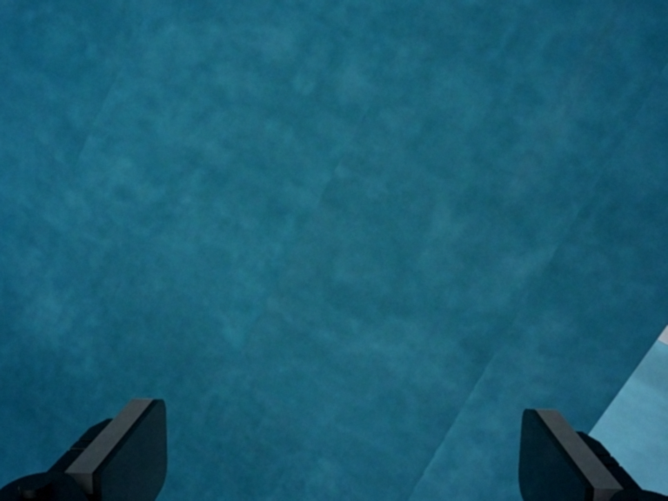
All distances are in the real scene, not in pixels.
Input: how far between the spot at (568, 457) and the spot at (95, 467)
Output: Approx. 3.5 inches.
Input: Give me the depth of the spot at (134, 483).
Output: Approx. 4.8 inches.
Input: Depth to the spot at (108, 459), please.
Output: Approx. 4.3 inches.
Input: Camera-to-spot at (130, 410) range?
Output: Approx. 5.2 inches.
